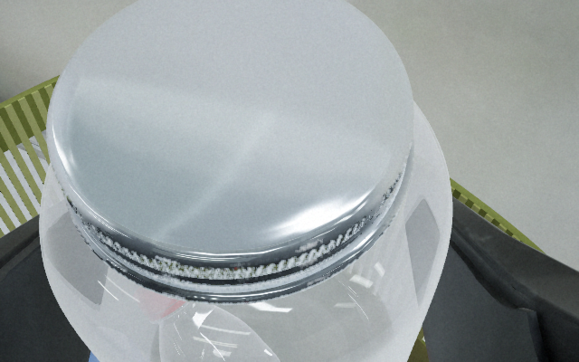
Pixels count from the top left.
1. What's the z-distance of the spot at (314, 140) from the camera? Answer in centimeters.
8.5 cm.
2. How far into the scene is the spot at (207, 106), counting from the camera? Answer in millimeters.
89 mm.
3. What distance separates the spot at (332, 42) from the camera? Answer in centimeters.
9.5 cm.
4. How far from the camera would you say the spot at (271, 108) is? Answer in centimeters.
8.8 cm.
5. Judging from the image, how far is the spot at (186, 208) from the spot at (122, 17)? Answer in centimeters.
3.7 cm.
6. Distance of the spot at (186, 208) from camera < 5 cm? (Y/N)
N.
